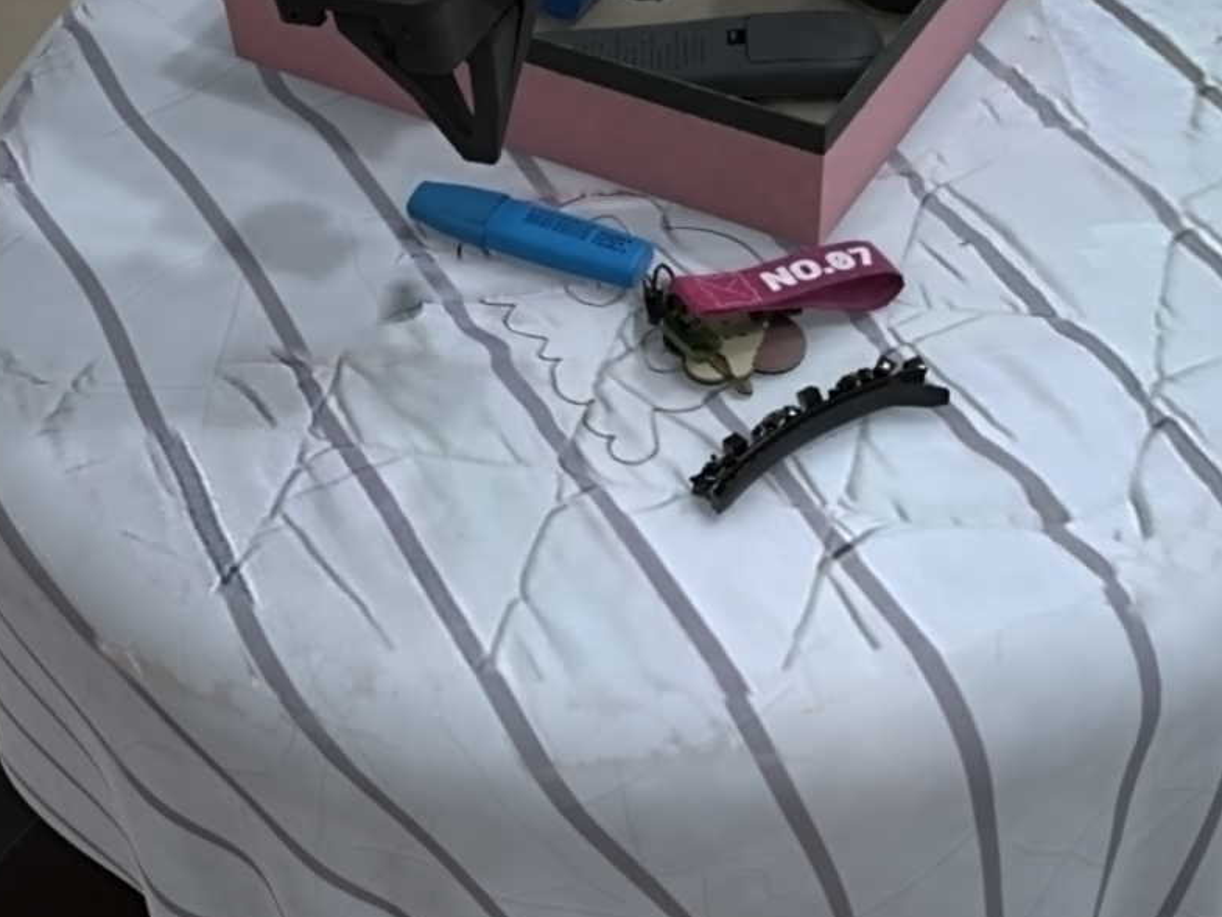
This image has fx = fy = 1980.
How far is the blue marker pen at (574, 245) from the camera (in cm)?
79.4
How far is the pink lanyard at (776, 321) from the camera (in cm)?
75.3
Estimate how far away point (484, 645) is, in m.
0.675
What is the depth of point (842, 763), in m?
0.657
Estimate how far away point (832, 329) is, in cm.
75.5
